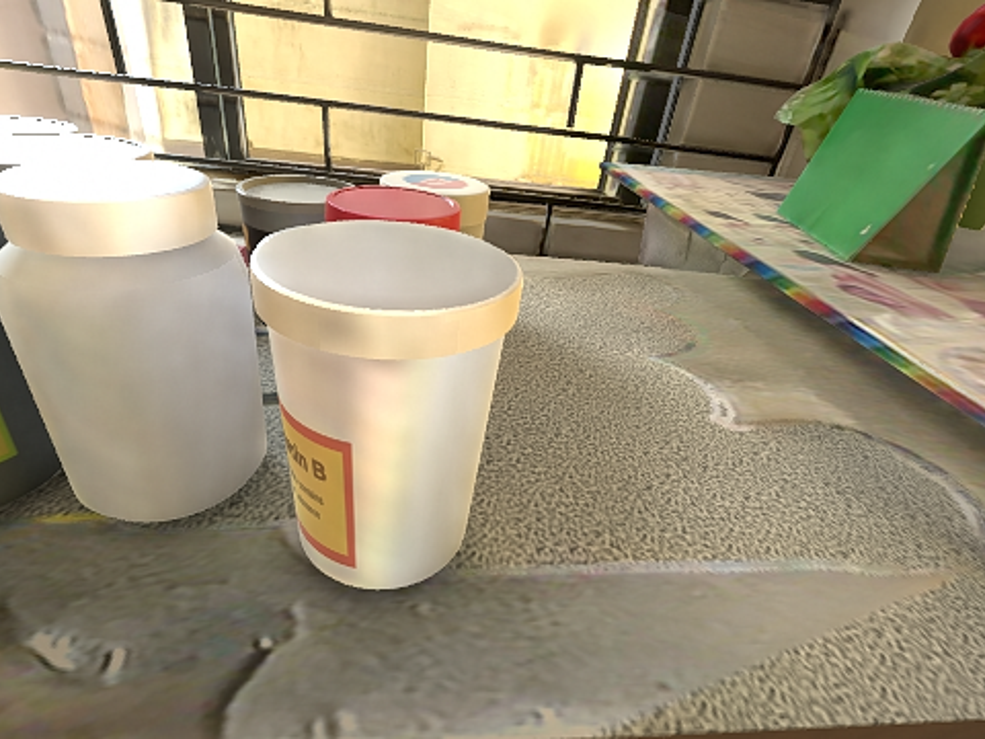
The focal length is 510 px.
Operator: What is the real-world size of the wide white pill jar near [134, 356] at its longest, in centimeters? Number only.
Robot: 14.7
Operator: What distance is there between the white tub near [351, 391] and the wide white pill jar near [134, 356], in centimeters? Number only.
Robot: 8.8
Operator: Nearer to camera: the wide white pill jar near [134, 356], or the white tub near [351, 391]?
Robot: white tub
